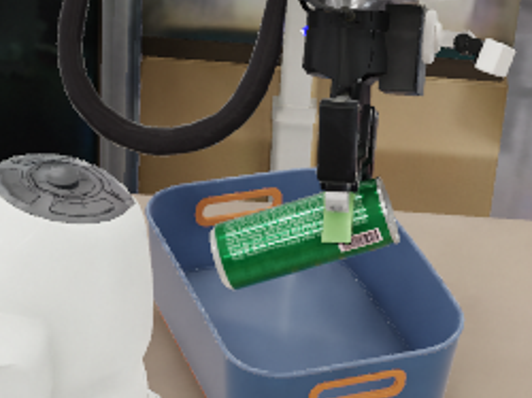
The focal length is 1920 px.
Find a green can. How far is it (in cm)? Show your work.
Position in the image: (239, 267)
Endpoints: (215, 260), (391, 209)
Apparent span = sqrt((391 - 215)**2 + (260 - 209)**2) = 183 px
Real span ~ 13.4 cm
Distance = focal length * real span / apparent span = 1920 * 13.4 / 183 = 140.6 cm
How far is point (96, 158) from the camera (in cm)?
302.3
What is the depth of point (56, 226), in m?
0.89
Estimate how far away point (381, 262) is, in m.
1.67
